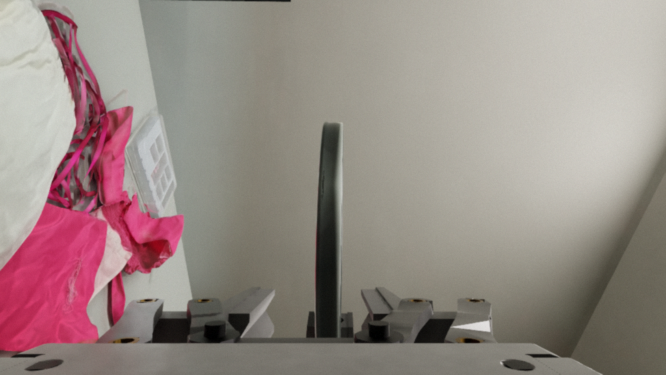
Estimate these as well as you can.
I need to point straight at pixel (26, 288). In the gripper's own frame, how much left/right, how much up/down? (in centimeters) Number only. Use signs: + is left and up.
+27.3, -1.2
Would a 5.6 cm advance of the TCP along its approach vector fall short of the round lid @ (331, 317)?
no
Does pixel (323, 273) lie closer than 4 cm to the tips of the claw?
yes
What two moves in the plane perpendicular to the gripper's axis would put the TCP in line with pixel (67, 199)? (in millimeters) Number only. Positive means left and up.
+286, +75
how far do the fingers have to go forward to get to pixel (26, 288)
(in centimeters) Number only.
14.6
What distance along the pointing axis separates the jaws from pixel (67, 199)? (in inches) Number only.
8.0
